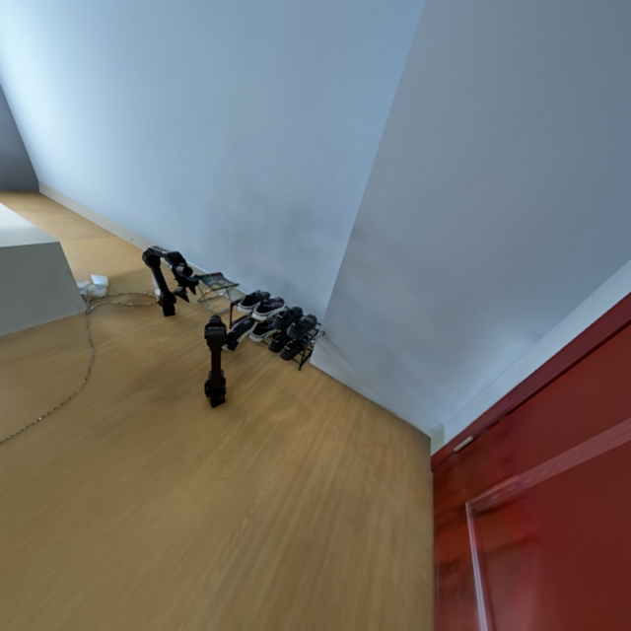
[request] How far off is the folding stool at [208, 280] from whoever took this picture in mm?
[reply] approximately 1517 mm
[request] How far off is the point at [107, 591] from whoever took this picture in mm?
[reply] approximately 565 mm
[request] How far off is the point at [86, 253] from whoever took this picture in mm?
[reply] approximately 1762 mm
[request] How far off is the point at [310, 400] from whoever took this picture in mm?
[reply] approximately 1179 mm
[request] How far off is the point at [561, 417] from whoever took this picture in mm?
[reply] approximately 589 mm
